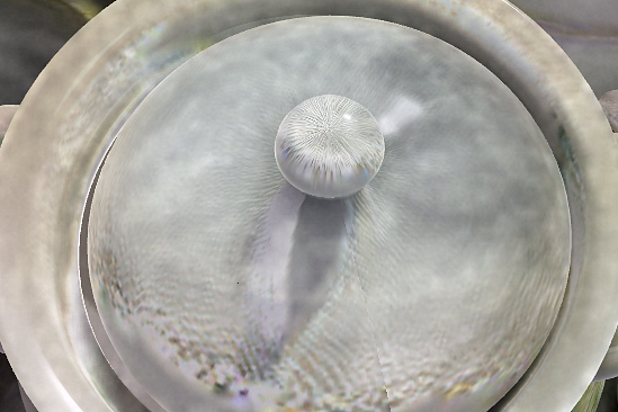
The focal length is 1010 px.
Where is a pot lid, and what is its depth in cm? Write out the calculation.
Position in the image: (453, 241)
Edge pixels: (90, 213), (569, 213)
Size in the image = 569 − 90 = 479 px
Physical size ≈ 11.9 cm
Depth = focal length × physical size ÷ size in the image = 1010 × 11.9 ÷ 479 = 25.1 cm
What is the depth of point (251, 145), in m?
0.241
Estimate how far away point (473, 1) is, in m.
0.283
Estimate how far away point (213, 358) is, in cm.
22.6
